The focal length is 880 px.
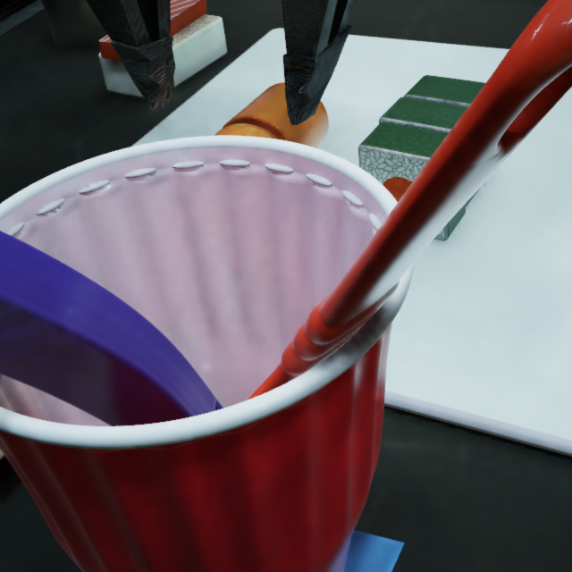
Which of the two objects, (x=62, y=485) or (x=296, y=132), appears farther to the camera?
(x=296, y=132)

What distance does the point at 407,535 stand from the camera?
0.251 m

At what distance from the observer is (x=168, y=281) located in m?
0.233

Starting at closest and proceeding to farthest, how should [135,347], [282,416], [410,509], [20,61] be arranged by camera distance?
[282,416], [135,347], [410,509], [20,61]

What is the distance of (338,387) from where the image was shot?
0.159 metres

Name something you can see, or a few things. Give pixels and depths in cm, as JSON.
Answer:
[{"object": "red utensil", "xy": [532, 63], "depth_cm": 9.7}]

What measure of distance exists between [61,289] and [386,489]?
141 millimetres

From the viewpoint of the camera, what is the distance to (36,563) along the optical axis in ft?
0.844

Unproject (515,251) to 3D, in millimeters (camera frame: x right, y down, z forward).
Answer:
(89, -13, 342)

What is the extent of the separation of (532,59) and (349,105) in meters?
0.367

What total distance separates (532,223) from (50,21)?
14.48 inches

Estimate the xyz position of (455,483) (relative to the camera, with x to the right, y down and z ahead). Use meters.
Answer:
(0.051, 0.059, 0.264)

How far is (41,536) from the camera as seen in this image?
26.5 centimetres

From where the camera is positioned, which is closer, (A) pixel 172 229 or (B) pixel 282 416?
(B) pixel 282 416

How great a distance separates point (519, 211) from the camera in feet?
1.194

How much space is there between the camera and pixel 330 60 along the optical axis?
0.324 meters

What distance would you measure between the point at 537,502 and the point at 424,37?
0.350 meters

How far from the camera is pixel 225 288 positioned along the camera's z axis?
0.236 metres
